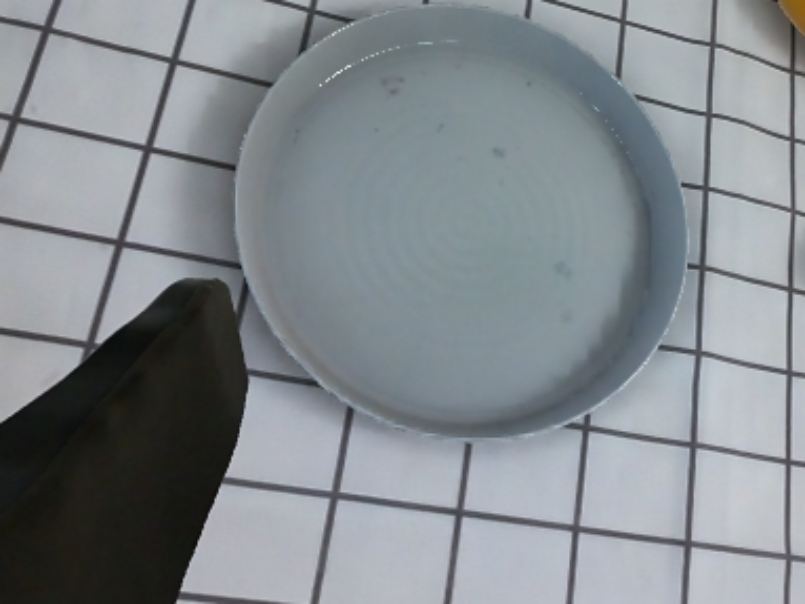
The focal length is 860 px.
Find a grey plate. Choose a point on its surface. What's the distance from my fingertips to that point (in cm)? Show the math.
Where the fingertips would meet: at (561, 325), depth ≈ 12.5 cm
Grey plate: at (480, 148), depth ≈ 37.3 cm
Forward = object depth - fingertip depth = 37.3 - 12.5 = 24.8 cm
Right of the fingertips ≈ -2.5 cm
Down from the fingertips ≈ -5.3 cm
Straight-line distance = sqrt(forward^2 + right^2 + down^2) = sqrt(24.8^2 + (-2.5)^2 + (-5.3)^2) = 25.5 cm
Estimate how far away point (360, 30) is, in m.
0.357
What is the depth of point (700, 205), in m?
0.399
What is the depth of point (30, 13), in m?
0.338
